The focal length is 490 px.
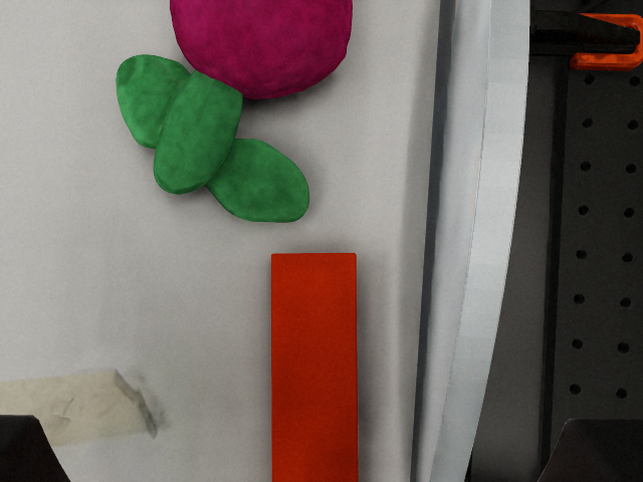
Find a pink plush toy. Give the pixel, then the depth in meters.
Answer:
[203, 104], 0.161 meters

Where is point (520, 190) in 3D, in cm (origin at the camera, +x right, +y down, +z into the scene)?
(12.2, -3.1, 30.0)

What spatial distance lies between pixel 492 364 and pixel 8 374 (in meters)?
0.25

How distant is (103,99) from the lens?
185mm

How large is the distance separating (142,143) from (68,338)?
7.8 centimetres

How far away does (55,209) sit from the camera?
0.18m

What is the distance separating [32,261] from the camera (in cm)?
18.5

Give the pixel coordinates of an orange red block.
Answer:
[316,415]

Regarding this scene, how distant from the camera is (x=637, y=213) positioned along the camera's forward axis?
0.28 meters

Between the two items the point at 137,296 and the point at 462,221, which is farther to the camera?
the point at 137,296

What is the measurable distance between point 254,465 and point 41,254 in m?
0.11

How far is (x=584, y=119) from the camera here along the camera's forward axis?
287mm

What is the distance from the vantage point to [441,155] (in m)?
0.18

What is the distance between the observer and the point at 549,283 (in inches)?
11.67

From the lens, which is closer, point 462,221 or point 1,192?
point 462,221

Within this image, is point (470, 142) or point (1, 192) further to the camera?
point (1, 192)

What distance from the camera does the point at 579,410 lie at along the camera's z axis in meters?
0.28

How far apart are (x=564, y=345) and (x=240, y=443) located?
198 mm

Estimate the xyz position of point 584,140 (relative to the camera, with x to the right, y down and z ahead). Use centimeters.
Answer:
(15.3, -5.9, 28.6)
